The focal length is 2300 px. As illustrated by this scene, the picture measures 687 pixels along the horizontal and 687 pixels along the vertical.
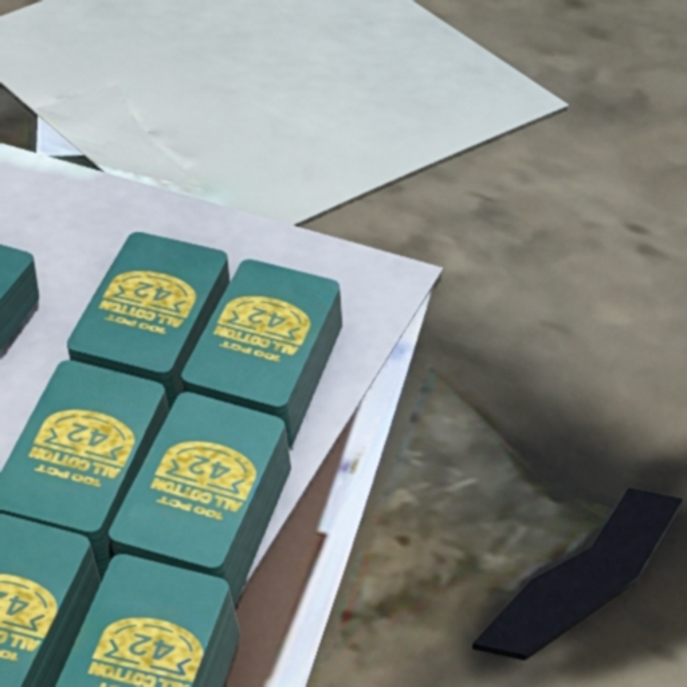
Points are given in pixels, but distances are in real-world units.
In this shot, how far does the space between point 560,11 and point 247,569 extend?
0.410 meters

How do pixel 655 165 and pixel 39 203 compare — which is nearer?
pixel 39 203

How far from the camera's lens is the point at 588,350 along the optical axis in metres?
0.897

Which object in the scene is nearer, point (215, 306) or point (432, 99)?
point (215, 306)

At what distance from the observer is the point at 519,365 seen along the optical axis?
2.910 feet

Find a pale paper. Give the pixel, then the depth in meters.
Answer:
[57,142], 0.976 meters

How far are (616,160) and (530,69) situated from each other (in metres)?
0.076

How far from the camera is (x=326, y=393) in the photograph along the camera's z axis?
85.8cm

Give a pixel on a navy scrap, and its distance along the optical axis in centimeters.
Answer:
[643,532], 81.6 centimeters

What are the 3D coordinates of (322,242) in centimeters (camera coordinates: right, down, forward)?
(-0.8, -4.1, 92.9)

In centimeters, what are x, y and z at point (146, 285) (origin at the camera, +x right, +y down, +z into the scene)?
(-7.4, -2.2, 86.1)

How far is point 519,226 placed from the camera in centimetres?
95.6

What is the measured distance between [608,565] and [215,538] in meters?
0.141

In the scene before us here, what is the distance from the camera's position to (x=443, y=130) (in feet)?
3.284

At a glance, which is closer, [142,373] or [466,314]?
[142,373]

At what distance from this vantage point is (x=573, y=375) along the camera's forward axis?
885 mm

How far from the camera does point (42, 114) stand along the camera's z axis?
989mm

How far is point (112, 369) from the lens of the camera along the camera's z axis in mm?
828

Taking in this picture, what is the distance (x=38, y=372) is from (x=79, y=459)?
8.2cm
